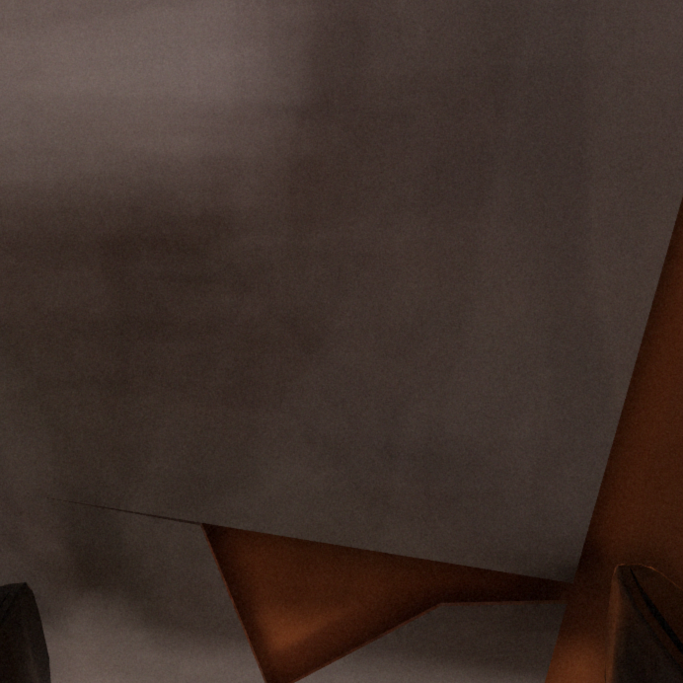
(1) Compute the depth of the spot at pixel column 16, row 493 in camera coordinates. (Unit: cm) Round it.
Solution: 10 cm
(2) depth from camera for the spot at pixel column 202, row 6
(Unit: cm) Round it.
Solution: 7 cm
(3) Can you tell if the spot at pixel column 383, row 636 is more than 4.9 cm away from the camera? (yes/no)
Solution: yes
